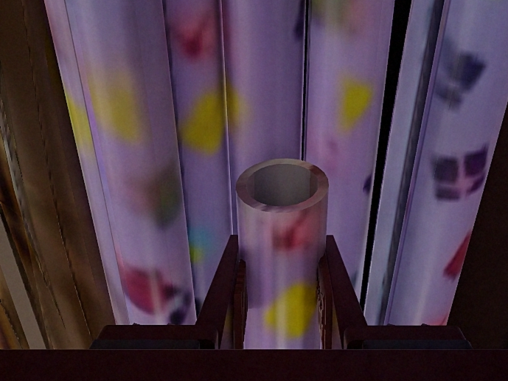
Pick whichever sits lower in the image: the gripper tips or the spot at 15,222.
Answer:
the gripper tips
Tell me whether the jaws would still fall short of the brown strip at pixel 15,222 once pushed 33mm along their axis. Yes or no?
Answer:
yes
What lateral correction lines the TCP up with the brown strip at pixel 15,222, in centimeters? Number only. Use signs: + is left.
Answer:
11.8
